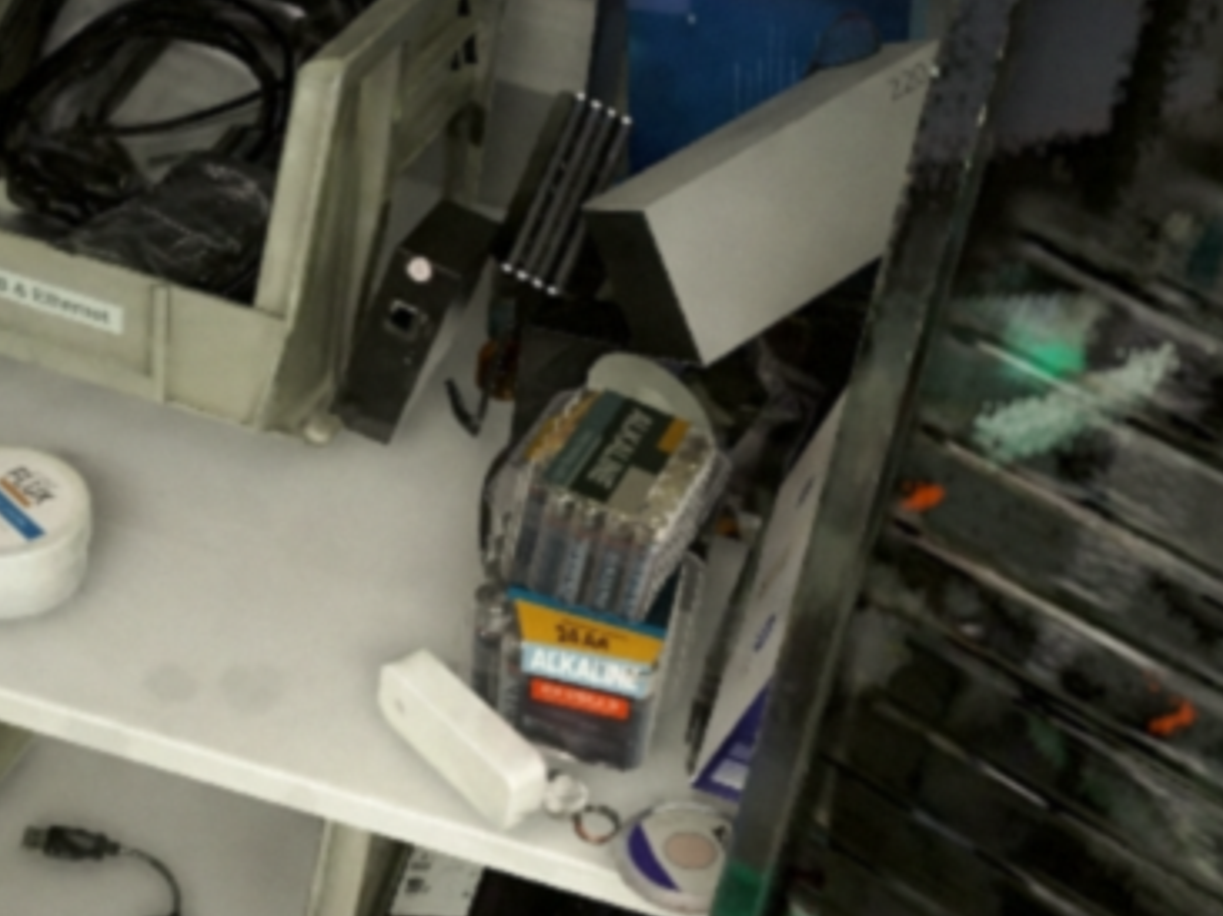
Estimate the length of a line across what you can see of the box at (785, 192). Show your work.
Physical size ≈ 7.4 cm
Endpoints: (741, 115), (837, 283)
Size in pixels = sqrt((837 - 741)^2 + (283 - 115)^2) = 193 px
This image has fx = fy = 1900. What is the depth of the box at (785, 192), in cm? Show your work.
Distance from the camera = focal length * physical size / size in pixels = 1900 * 7.4 / 193 = 72.8 cm
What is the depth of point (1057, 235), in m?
0.40
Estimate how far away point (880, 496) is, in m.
0.46
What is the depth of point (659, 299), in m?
0.69
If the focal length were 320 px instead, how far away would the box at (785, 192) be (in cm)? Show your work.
Distance from the camera = focal length * physical size / size in pixels = 320 * 7.4 / 193 = 12.3 cm
